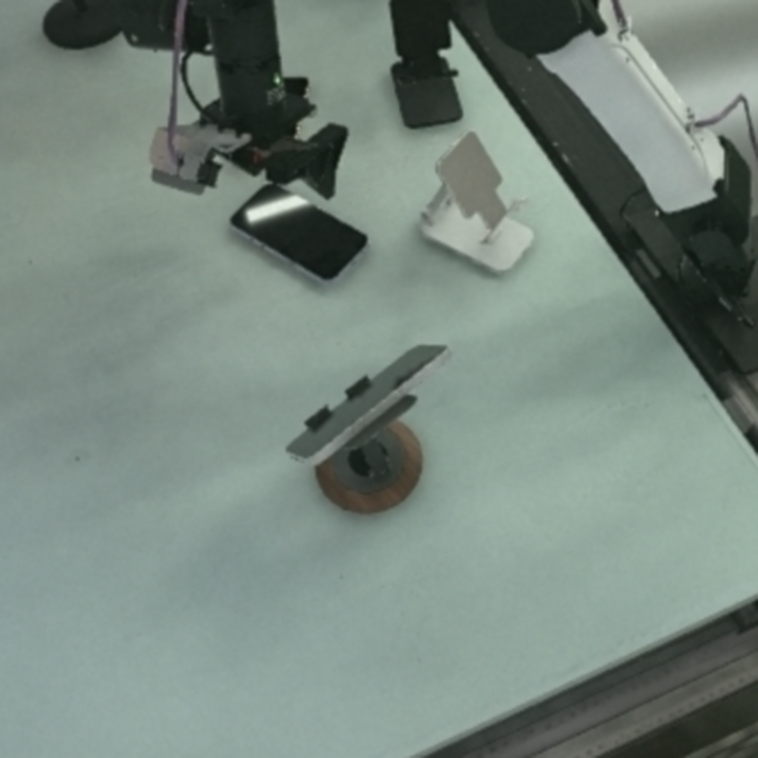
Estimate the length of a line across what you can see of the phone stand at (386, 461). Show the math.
Real size ≈ 9.1 cm
Edges: (334, 503), (416, 438)
Apparent size = √((416 − 334)² + (503 − 438)²) = 105 px
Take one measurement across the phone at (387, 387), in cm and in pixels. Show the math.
Real size ≈ 15.0 cm
Edges: (295, 460), (442, 345)
Apparent size = √((442 − 295)² + (460 − 345)²) = 187 px
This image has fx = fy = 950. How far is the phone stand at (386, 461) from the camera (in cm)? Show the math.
Depth = focal length × real size / apparent size = 950 × 9.1 / 105 = 82.3 cm
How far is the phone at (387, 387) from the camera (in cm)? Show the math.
Depth = focal length × real size / apparent size = 950 × 15.0 / 187 = 76.2 cm
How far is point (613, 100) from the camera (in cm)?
73.6
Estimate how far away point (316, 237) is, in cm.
98.1
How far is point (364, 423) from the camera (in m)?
0.722
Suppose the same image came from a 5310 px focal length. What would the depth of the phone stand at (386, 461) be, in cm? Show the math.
Depth = focal length × real size / apparent size = 5310 × 9.1 / 105 = 460.2 cm
